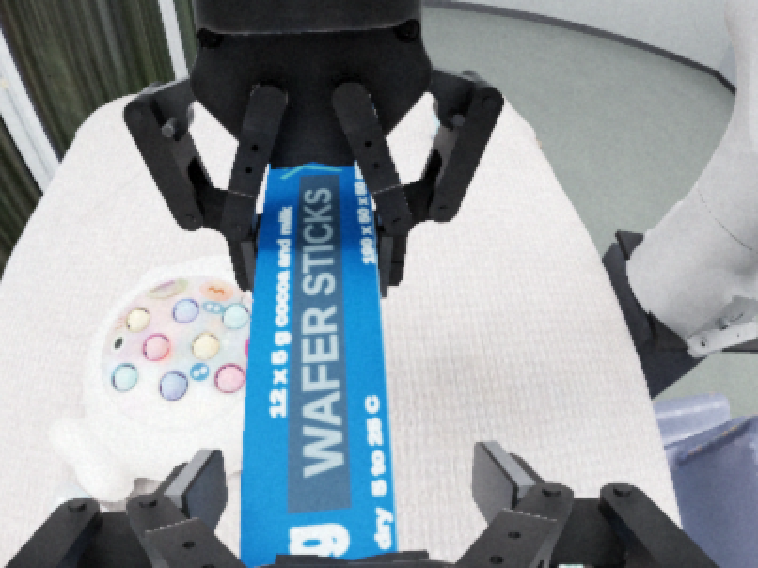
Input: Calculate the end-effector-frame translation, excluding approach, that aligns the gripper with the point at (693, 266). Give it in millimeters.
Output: Right: 354 millimetres, up: 87 millimetres
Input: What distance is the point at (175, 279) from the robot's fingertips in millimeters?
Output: About 285 millimetres
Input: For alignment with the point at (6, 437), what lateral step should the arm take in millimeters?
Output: Left: 334 millimetres
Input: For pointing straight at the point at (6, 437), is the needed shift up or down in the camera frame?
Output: Down
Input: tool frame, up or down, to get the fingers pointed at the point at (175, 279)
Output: Up
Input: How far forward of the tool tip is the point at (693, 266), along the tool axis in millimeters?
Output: About 207 millimetres
